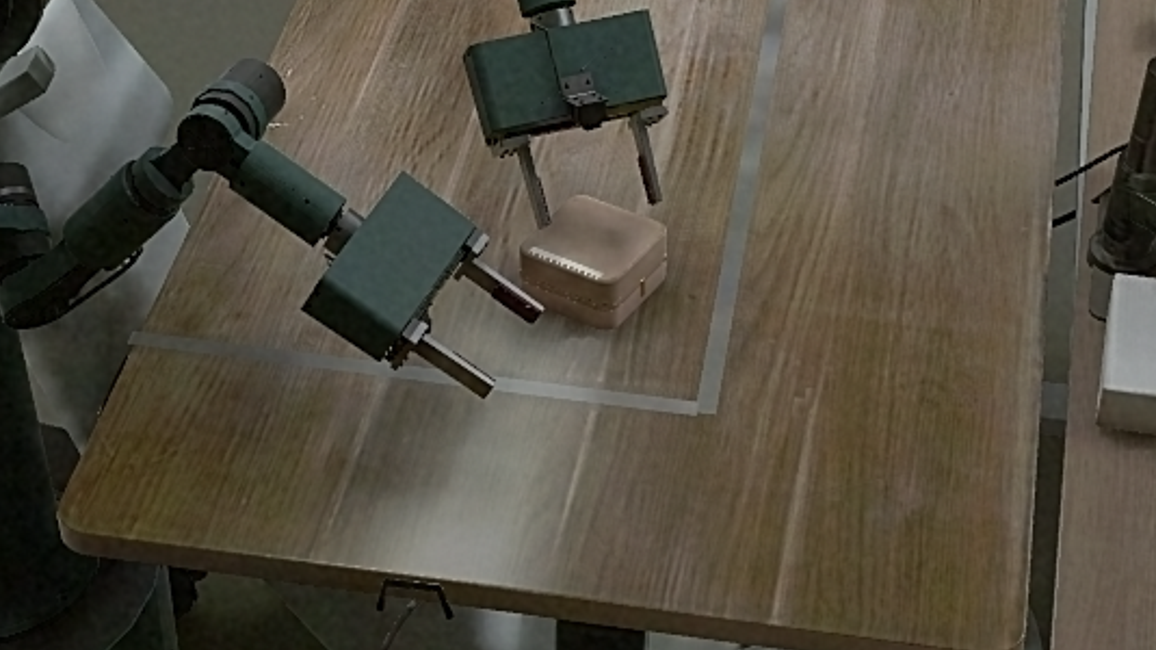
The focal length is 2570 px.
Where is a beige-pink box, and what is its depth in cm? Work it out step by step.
Pixel: (596, 258)
Edge pixels: (526, 238), (658, 285)
Apparent size = √((658 - 526)² + (285 - 238)²) = 140 px
True size ≈ 11.9 cm
Distance from the camera = focal length × true size / apparent size = 2570 × 11.9 / 140 = 218.4 cm
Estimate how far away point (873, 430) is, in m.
2.00
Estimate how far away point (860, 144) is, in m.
2.29
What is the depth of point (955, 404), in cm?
202.1
